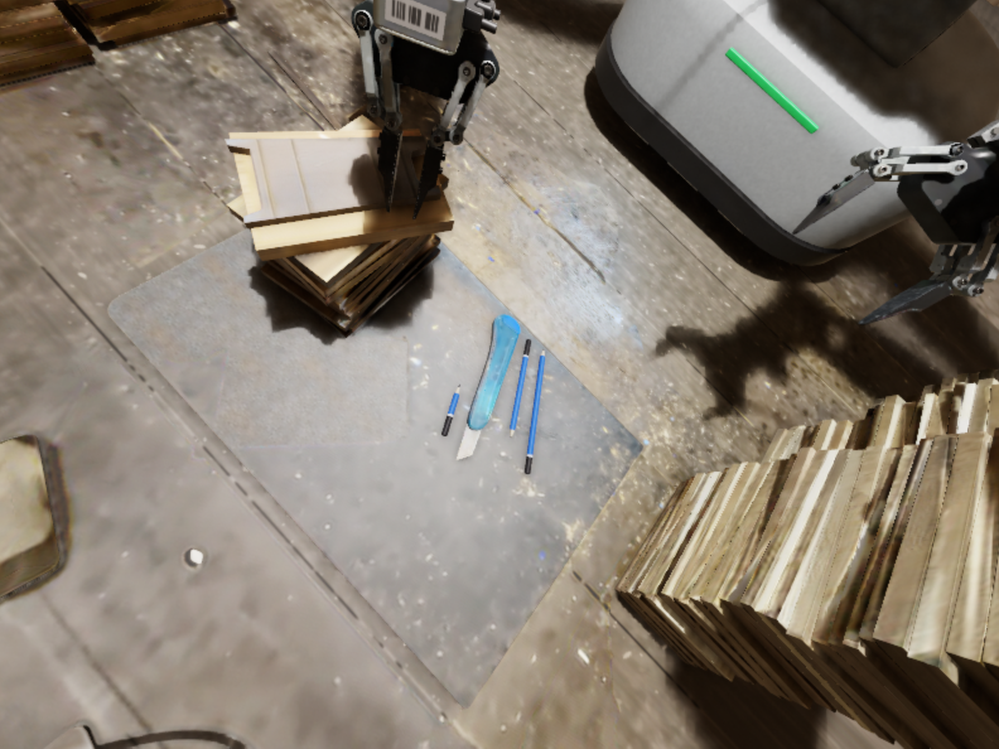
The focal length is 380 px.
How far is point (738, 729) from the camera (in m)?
0.44
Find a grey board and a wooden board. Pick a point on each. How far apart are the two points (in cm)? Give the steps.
Grey board: pixel (232, 356), depth ≈ 41.3 cm
Wooden board: pixel (279, 235), depth ≈ 31.3 cm
Difference in the image plane ≈ 14.9 cm
Depth difference = 41.3 - 31.3 = 10.0 cm
Straight-line distance = √(difference in the image plane² + depth difference²) = √(14.9² + 10.0²) = 17.9 cm
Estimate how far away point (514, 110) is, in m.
0.68
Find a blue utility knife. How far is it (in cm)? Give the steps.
Position in the image: (479, 416)
Edges: (472, 453), (509, 316)
Apparent size = √((509 - 472)² + (453 - 316)²) = 142 px
True size ≈ 17.9 cm
Distance from the camera = focal length × true size / apparent size = 380 × 17.9 / 142 = 47.9 cm
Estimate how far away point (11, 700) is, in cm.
31.0
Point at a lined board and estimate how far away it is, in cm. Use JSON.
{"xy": [355, 178], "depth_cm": 33.9}
